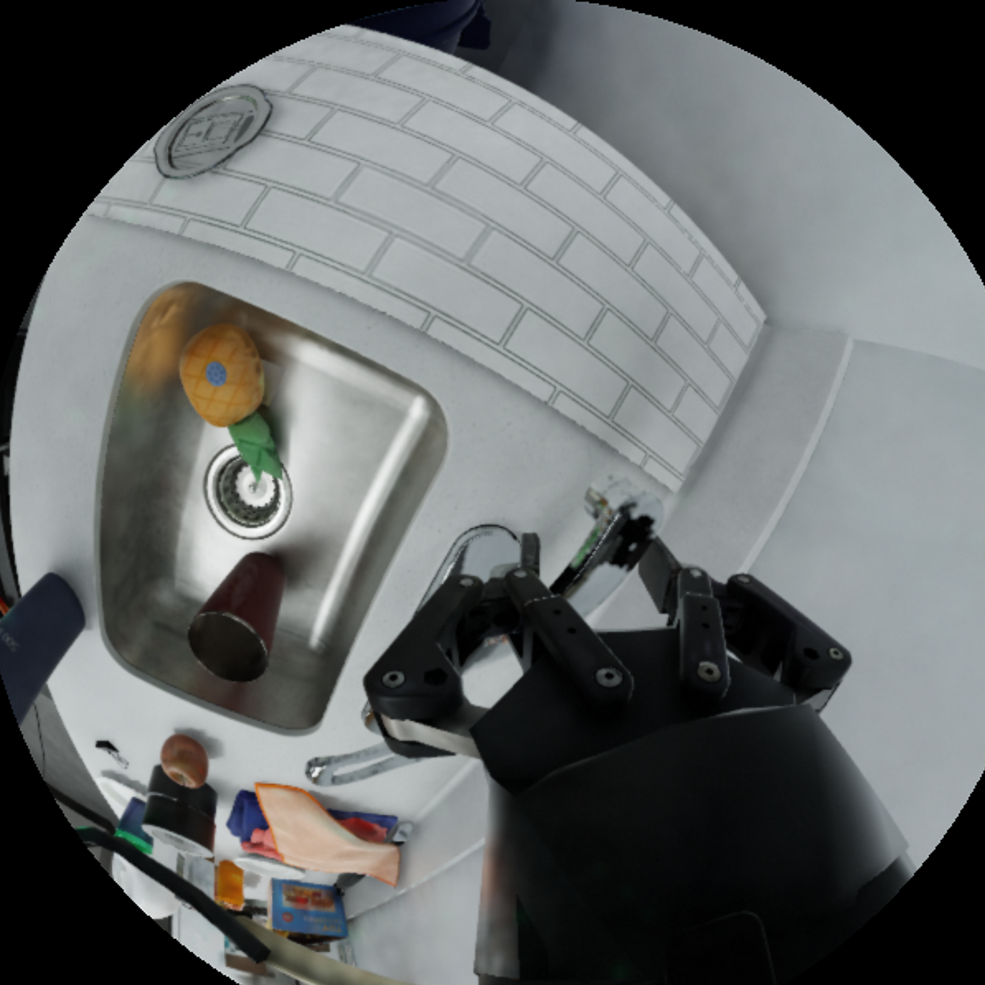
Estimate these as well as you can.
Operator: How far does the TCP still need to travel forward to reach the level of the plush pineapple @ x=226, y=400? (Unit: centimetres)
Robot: 9.6
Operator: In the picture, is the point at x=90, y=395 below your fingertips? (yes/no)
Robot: No
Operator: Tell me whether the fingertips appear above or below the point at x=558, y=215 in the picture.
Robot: Below
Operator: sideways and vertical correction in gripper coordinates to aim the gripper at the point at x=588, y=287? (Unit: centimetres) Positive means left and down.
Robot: [-1.3, -14.8]
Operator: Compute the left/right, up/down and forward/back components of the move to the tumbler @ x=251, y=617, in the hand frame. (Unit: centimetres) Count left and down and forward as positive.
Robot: [+27.4, +10.2, +5.0]
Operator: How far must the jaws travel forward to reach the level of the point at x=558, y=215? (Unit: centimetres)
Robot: 9.8
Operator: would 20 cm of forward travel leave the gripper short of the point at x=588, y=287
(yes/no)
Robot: No
